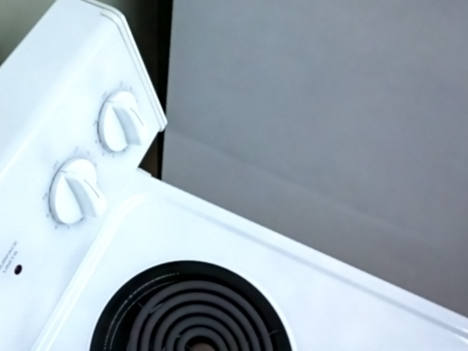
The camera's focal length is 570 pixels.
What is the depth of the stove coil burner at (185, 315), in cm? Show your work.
Physical size ≈ 11.7 cm
Opposite edges: (137, 315), (258, 315)
Size in the image = 258 - 137 = 121 px
Depth = focal length * physical size / size in the image = 570 * 11.7 / 121 = 55.1 cm
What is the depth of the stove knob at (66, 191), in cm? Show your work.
Physical size ≈ 3.4 cm
Opposite edges: (49, 195), (96, 186)
Size in the image = sqrt((96 - 49)^2 + (195 - 186)^2) = 48 px
Depth = focal length * physical size / size in the image = 570 * 3.4 / 48 = 40.4 cm
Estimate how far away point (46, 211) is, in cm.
41.5
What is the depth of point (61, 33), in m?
0.441
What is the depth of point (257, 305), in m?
0.564
